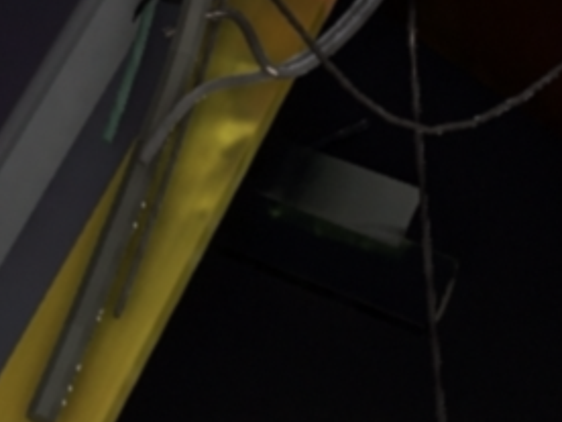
Tell me the distance from the camera to the spot at (277, 208). [cm] No need to be exact. Digits only.
205
I need the actual distance from the spot at (206, 19) to the spot at (277, 208), not the on-screen one. [cm] No need to be exact. Digits only.
83
How far off is the spot at (261, 9) from the spot at (448, 215) in cm? No need to be exact. Digits only.
90
